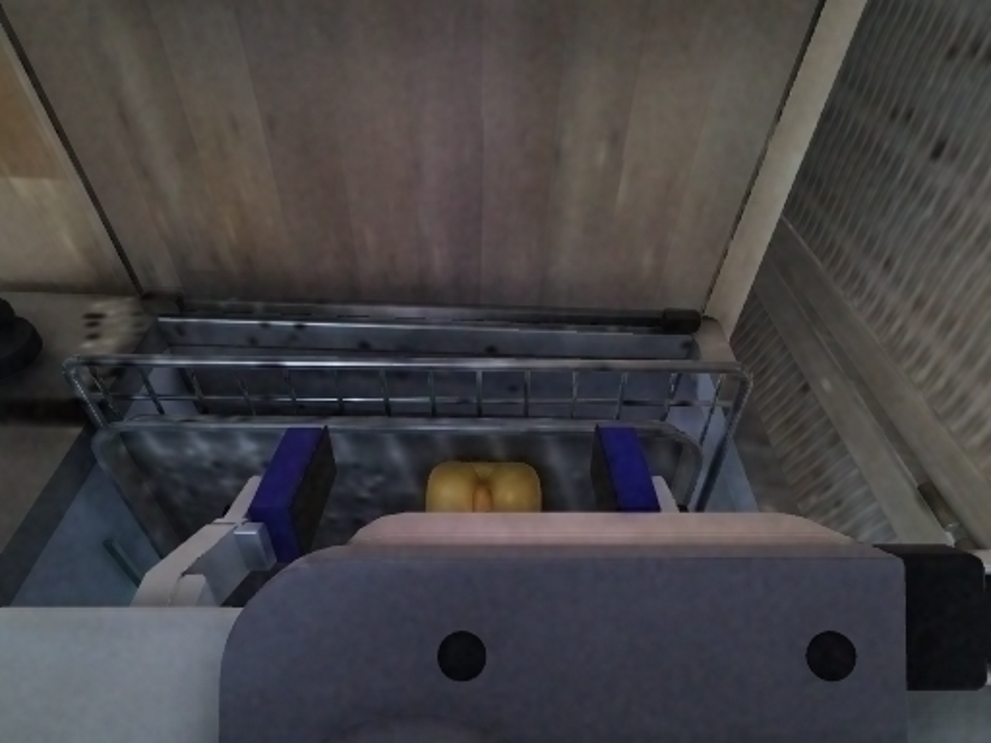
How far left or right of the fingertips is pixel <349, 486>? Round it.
I'd say 6 centimetres left.
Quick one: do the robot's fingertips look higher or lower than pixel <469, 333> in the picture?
The robot's fingertips are lower in the picture.
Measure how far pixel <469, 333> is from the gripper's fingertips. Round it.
About 12 centimetres from pixel <469, 333>.
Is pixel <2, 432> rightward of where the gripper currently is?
No.
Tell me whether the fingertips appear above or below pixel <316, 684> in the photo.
The fingertips appear above pixel <316, 684> in the photo.
